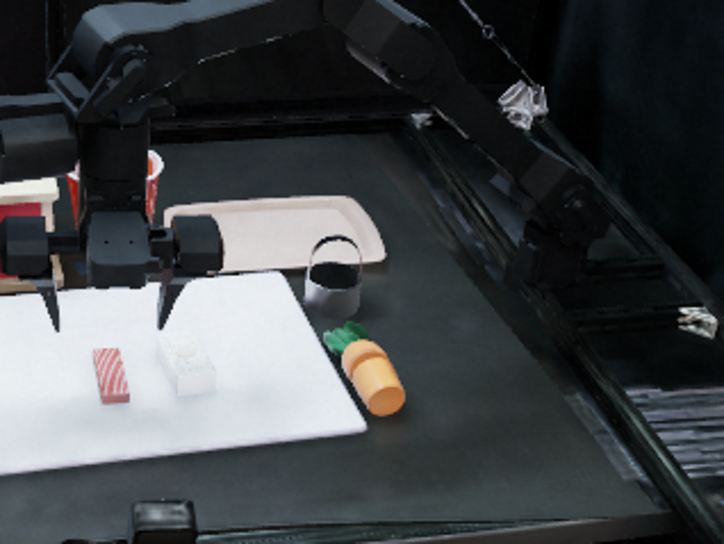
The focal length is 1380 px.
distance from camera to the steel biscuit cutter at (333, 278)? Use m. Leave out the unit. 1.41
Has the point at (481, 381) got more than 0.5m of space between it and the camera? Yes.
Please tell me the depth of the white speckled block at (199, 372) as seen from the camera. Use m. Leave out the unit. 1.21
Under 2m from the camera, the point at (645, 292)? Yes.
